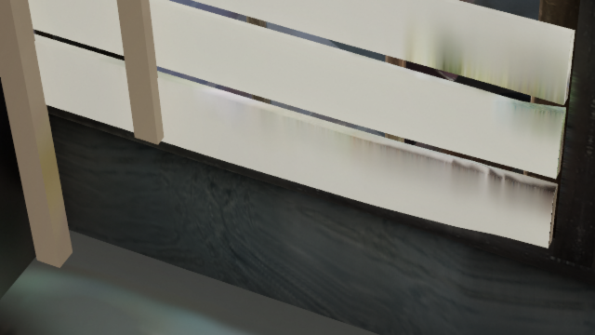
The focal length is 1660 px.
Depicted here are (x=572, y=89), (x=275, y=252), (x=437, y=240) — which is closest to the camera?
(x=572, y=89)

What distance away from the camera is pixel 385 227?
2.48m

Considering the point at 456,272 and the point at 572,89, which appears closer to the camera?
the point at 572,89

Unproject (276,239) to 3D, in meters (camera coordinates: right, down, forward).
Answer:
(-0.033, 0.113, 2.606)

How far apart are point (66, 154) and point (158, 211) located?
0.583 ft

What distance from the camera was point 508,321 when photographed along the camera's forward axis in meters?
2.49

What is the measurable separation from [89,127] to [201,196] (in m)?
0.21

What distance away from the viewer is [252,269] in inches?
105.61

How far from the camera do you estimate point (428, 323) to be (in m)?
2.57

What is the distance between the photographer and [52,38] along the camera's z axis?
2613 millimetres

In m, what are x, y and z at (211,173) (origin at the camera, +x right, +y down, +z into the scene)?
(-0.133, 0.009, 2.573)

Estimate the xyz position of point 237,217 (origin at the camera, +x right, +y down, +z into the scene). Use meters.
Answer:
(-0.094, 0.078, 2.614)

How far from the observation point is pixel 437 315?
8.375 feet

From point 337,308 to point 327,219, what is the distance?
0.645ft

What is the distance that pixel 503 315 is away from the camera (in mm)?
2485

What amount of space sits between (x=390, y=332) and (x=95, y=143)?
0.56 metres

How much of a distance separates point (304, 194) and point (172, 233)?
29.0cm

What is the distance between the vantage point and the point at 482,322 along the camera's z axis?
2515 millimetres

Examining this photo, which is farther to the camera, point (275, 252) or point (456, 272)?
point (275, 252)

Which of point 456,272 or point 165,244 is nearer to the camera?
point 456,272

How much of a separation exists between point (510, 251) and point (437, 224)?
4.54 inches

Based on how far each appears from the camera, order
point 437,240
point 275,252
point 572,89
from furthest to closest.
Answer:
point 275,252, point 437,240, point 572,89

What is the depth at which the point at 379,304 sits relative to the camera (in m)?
2.60
